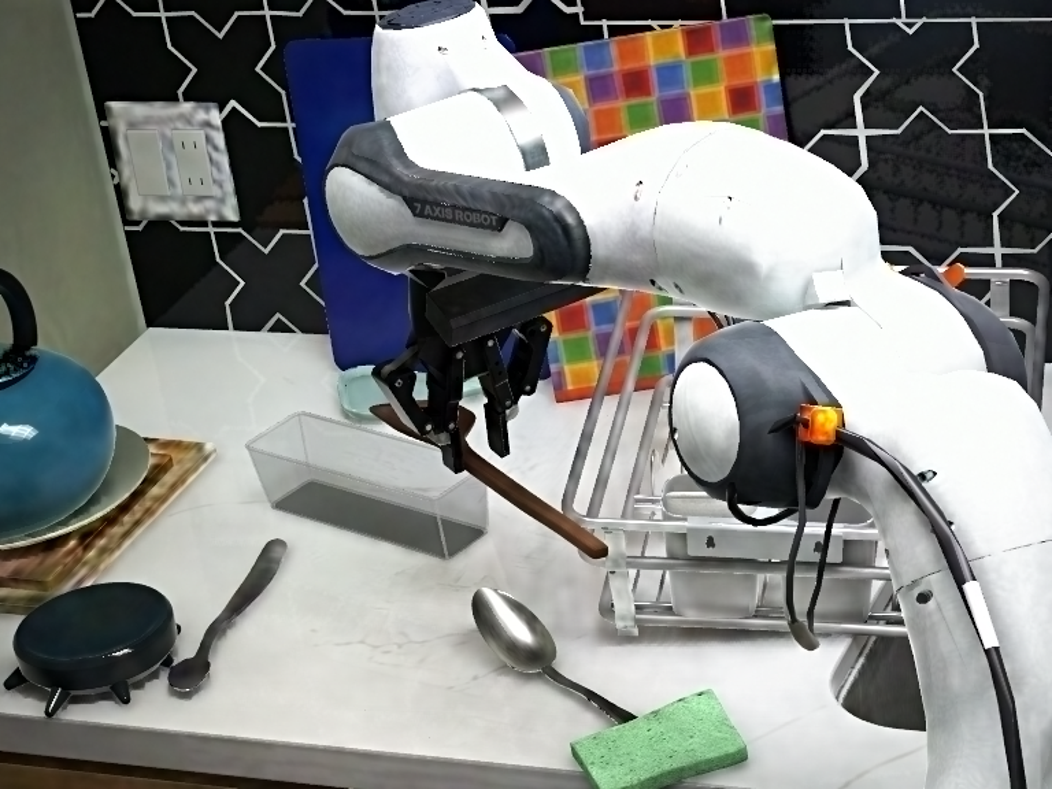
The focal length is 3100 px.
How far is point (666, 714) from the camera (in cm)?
219.1
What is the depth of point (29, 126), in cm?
280.1
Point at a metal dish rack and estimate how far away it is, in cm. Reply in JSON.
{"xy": [617, 600], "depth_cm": 230.1}
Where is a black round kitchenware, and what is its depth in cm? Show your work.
Position in the image: (136, 630)
Edges: (16, 661), (180, 631)
Size in pixels = sqrt((180 - 16)^2 + (661 - 631)^2) = 167 px
Actual size: about 12.8 cm
Distance from the camera = focal length * actual size / size in pixels = 3100 * 12.8 / 167 = 237.6 cm
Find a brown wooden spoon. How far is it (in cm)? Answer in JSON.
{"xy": [481, 467], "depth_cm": 224.6}
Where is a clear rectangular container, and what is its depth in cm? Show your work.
Position in the image: (396, 504)
Edges: (353, 532), (382, 433)
Size in pixels = sqrt((382 - 353)^2 + (532 - 433)^2) = 103 px
Actual size: about 8.7 cm
Distance from the camera = focal length * actual size / size in pixels = 3100 * 8.7 / 103 = 261.8 cm
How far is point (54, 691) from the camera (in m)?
2.36
